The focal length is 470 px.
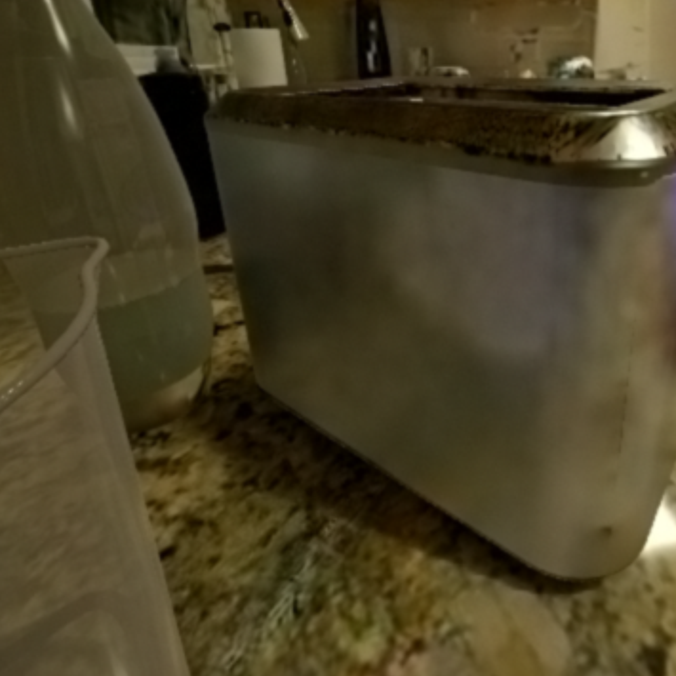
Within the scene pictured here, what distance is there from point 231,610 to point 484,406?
139mm

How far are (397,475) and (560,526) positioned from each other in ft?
0.296

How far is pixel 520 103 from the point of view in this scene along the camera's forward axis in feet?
0.798

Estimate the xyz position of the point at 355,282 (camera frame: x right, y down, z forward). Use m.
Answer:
(0.013, -0.028, 0.216)

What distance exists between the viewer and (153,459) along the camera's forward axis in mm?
338

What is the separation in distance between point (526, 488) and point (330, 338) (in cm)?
11.5

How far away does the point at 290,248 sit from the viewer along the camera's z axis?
0.802 ft

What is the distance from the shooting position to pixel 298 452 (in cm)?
31.6

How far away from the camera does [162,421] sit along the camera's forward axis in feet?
1.170

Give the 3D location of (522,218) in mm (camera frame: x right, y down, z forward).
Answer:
(59, -37, 132)

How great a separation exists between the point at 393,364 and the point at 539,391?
0.075 metres

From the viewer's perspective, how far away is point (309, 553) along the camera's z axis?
26.2 cm

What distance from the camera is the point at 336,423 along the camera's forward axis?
28.6 centimetres

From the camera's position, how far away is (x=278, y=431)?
1.096ft
